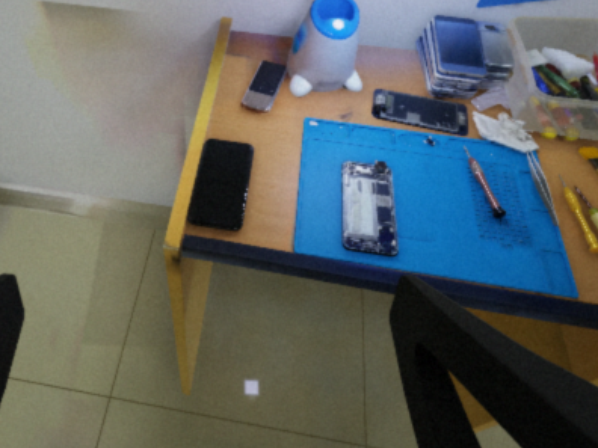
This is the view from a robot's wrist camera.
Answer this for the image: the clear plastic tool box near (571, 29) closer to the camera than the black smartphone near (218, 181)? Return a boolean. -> false
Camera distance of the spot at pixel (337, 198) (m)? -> 0.649
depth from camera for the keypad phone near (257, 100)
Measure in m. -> 0.708
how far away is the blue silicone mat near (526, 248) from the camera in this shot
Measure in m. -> 0.657
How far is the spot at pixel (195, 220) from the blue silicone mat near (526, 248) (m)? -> 0.401
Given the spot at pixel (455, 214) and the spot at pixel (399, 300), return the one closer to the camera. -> spot at pixel (399, 300)
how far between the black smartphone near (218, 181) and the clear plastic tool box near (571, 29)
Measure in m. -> 0.609
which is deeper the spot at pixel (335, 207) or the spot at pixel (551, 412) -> spot at pixel (335, 207)
